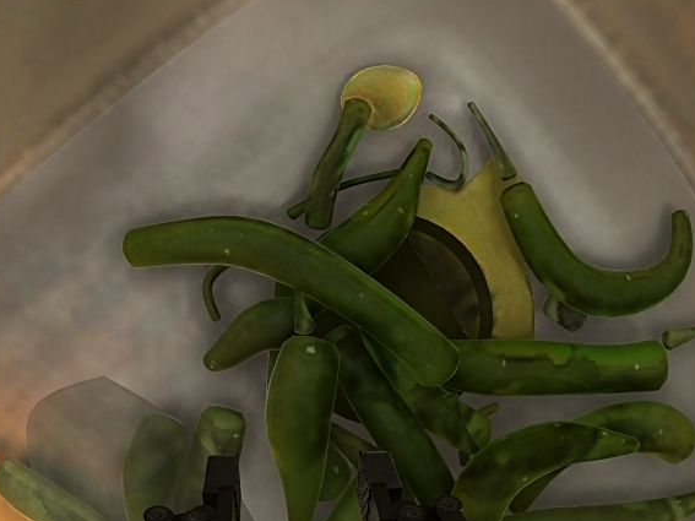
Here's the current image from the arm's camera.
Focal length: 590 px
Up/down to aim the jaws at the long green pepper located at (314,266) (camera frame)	Up.
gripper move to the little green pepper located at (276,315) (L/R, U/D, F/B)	Left: 0.5 centimetres / up: 2.9 centimetres / forward: 4.7 centimetres.
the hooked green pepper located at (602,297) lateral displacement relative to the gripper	Right: 11.8 centimetres.
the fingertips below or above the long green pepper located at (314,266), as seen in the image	Below.
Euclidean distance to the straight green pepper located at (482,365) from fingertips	8.5 centimetres.
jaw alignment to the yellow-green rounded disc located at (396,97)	Right: 4.2 centimetres / up: 10.0 centimetres.
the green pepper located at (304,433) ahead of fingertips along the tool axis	1.9 centimetres.
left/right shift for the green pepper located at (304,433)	Right: 0.3 centimetres.
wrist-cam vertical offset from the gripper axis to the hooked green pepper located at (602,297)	Up: 3.3 centimetres.
